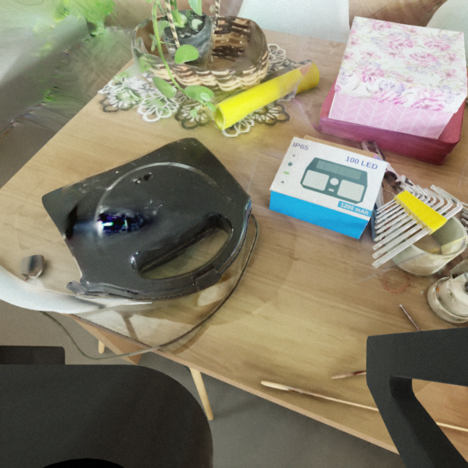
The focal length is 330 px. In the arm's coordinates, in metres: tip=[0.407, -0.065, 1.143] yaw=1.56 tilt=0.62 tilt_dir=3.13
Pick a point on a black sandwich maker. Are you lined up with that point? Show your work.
Black sandwich maker: pixel (152, 192)
Going straight down, the gripper lands at: (234, 442)
Gap right in the image ≈ -0.101 m
Gap up in the image ≈ 0.261 m
Image right, in the arm's axes = (cos(yaw), sin(yaw)) = (cos(1.56), sin(1.56)) = (0.011, 1.000)
Image up, in the arm's axes = (-sin(yaw), cos(yaw)) = (-1.000, 0.011)
Move = gap right × image right + gap up × image up = -0.101 × (0.011, 1.000) + 0.261 × (-1.000, 0.011) = (-0.262, -0.098) m
Target = tip + move = (0.407, -0.065) + (-0.262, -0.098) = (0.145, -0.163) m
Distance to move = √((-0.262)² + (-0.098)²) = 0.280 m
Lined up (within 0.02 m)? 0.280 ≥ 0.02, so no
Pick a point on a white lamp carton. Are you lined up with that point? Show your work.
White lamp carton: pixel (334, 178)
Going straight down, the gripper lands at: (234, 442)
Gap right in the image ≈ 0.145 m
Gap up in the image ≈ 0.296 m
Image right, in the arm's axes = (cos(yaw), sin(yaw)) = (cos(1.56), sin(1.56)) = (0.011, 1.000)
Image up, in the arm's axes = (-sin(yaw), cos(yaw)) = (-1.000, 0.011)
Move = gap right × image right + gap up × image up = 0.145 × (0.011, 1.000) + 0.296 × (-1.000, 0.011) = (-0.294, 0.148) m
Target = tip + move = (0.407, -0.065) + (-0.294, 0.148) = (0.113, 0.083) m
Distance to move = √((-0.294)² + 0.148²) = 0.329 m
Lined up (within 0.02 m)? 0.329 ≥ 0.02, so no
